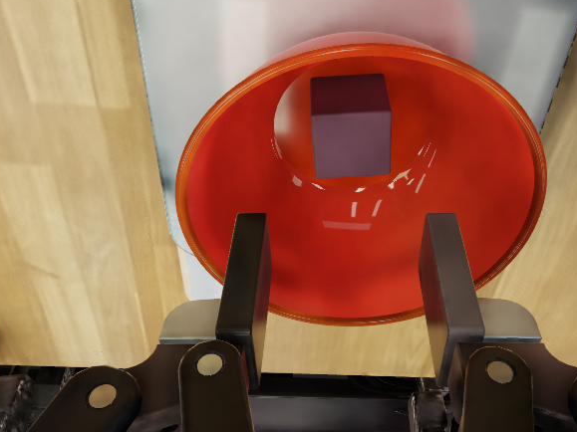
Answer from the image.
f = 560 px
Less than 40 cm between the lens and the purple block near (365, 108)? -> yes
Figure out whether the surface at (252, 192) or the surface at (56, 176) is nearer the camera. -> the surface at (252, 192)
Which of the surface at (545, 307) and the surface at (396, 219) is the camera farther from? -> the surface at (545, 307)
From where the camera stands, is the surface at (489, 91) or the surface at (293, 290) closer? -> the surface at (489, 91)
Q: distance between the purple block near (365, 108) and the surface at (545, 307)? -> 21.2 cm
